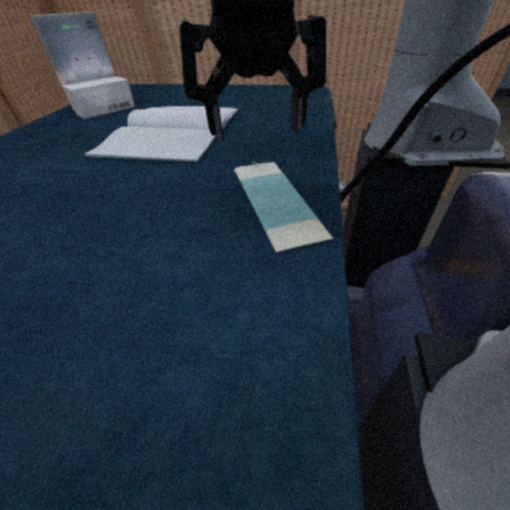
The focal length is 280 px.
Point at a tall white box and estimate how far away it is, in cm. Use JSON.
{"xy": [69, 49], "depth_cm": 63.0}
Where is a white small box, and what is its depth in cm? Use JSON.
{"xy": [119, 98], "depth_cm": 69.3}
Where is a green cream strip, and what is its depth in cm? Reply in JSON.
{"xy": [286, 231], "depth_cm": 32.6}
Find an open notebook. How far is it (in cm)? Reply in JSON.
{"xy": [171, 142], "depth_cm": 52.8}
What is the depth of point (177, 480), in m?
0.163
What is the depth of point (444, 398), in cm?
17.2
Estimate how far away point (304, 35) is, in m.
0.273
